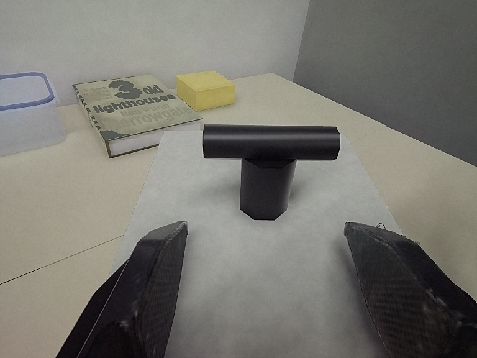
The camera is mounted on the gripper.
What's the minimum gripper opening that fits around the yellow box at column 196, row 89? No need to be exact. Say it as you would aloud. Answer: fourteen centimetres
camera to the book distance pls
No need to be exact. Say it as you would aloud. Answer: forty-seven centimetres
Who is nearer to the camera, the clear plastic box at column 35, row 126 or the yellow box at column 196, row 89? Answer: the clear plastic box
